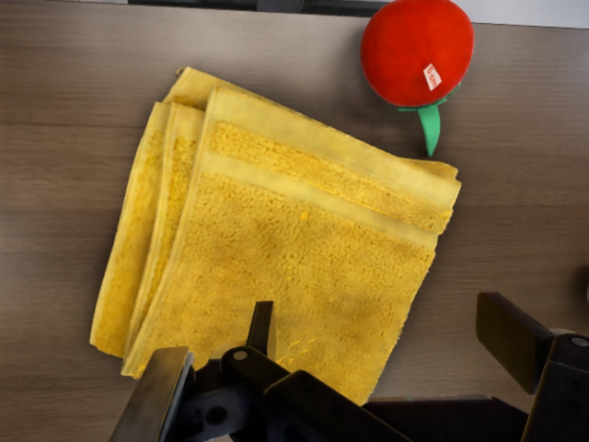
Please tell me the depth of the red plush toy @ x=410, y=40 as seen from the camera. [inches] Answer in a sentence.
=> In camera coordinates, the red plush toy @ x=410, y=40 has a depth of 6.2 in.
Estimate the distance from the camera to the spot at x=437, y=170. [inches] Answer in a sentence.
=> The distance between the camera and the spot at x=437, y=170 comes out to 8.2 in.
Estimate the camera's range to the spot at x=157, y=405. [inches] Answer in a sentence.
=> The distance between the lens and the spot at x=157, y=405 is 3.2 in.
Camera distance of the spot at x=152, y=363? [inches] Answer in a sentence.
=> The distance between the lens and the spot at x=152, y=363 is 3.8 in.
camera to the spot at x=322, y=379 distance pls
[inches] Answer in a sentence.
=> In camera coordinates, the spot at x=322, y=379 has a depth of 8.6 in.
